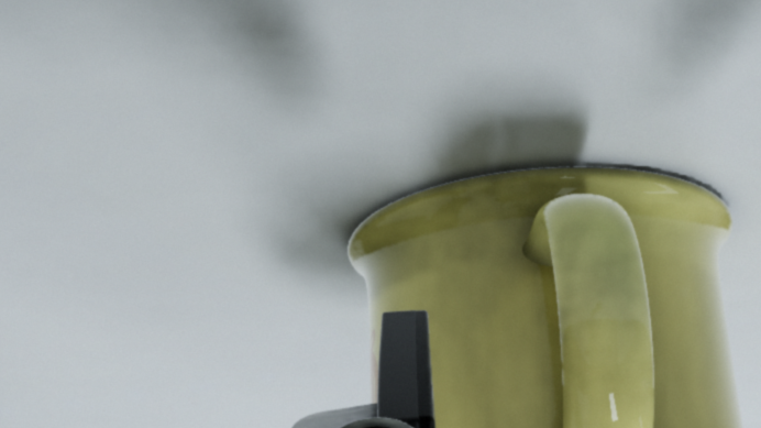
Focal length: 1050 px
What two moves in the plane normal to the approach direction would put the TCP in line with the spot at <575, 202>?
0.1 inches to the left, 0.6 inches up
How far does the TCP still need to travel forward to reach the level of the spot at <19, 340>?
6.2 inches
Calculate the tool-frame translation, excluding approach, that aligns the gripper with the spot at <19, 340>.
6.3 inches to the left, 2.8 inches down
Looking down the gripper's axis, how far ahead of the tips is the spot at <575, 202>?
1.2 inches
